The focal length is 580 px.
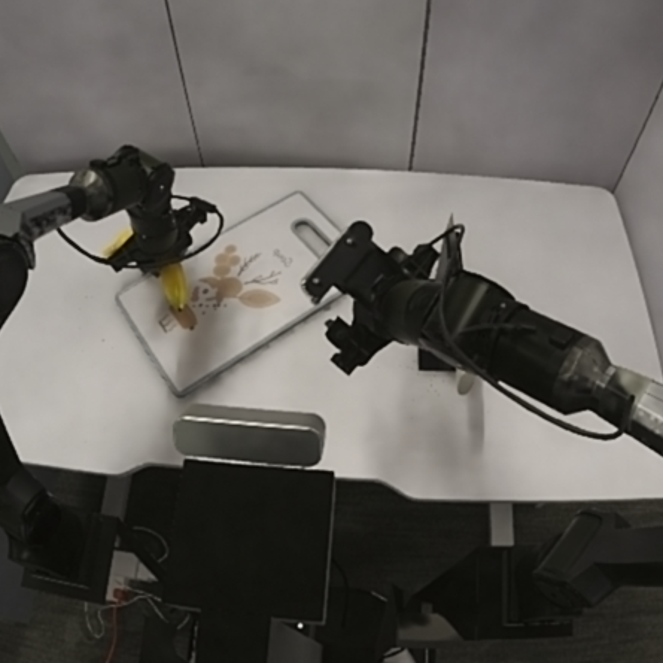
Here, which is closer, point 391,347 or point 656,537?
point 656,537

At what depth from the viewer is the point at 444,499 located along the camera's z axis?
0.716 meters

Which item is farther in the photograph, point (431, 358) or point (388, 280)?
point (431, 358)

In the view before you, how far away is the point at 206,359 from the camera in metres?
0.816

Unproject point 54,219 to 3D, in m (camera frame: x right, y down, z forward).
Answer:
(-0.251, -0.102, 0.483)

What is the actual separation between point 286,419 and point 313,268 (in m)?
0.217

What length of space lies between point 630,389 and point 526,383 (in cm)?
7.0

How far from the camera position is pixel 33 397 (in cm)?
80.0

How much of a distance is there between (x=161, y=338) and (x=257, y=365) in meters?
0.150

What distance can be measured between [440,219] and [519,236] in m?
0.137

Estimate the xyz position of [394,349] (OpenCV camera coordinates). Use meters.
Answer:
(0.089, 0.026, 0.831)

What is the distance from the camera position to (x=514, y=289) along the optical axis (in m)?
0.883

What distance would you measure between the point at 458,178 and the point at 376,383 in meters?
0.442

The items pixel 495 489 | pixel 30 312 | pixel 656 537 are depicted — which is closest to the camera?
pixel 656 537

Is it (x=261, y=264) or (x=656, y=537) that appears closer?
(x=656, y=537)

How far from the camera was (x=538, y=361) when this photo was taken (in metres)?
0.356

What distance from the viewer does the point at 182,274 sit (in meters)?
0.802

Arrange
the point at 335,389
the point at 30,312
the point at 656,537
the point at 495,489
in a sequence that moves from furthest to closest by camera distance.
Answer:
the point at 30,312, the point at 335,389, the point at 495,489, the point at 656,537

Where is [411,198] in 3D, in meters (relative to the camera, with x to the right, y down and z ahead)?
(0.139, -0.230, 0.988)

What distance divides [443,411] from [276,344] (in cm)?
25.5

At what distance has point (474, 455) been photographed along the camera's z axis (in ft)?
2.441

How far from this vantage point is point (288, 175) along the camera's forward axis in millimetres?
1025

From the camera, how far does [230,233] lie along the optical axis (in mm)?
940
